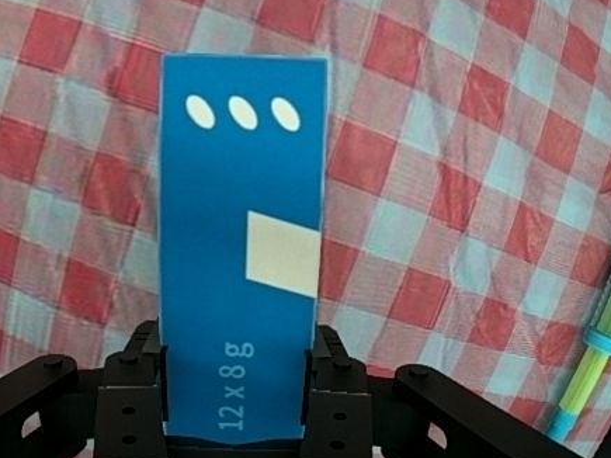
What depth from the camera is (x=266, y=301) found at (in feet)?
0.39

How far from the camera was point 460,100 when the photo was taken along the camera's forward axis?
244 millimetres

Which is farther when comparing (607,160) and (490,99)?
(607,160)

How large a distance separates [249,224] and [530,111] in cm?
21.5

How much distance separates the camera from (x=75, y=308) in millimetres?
238

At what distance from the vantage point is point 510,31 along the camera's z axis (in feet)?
0.79

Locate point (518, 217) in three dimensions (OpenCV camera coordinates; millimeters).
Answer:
(131, -5, 264)

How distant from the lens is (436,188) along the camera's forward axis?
9.94 inches

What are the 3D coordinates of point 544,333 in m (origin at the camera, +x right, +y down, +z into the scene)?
(0.165, 0.073, 0.285)

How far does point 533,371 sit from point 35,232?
332 mm

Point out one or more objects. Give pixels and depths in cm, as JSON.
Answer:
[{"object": "blue cookie box", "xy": [263, 295], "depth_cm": 11.8}]

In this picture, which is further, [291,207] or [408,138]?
[408,138]

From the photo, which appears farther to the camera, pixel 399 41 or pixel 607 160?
pixel 607 160

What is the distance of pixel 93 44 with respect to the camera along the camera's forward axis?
21.1 centimetres

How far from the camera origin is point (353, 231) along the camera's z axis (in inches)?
9.86

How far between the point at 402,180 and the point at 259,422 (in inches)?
6.36

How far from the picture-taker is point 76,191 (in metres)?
0.23

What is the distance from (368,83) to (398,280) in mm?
110
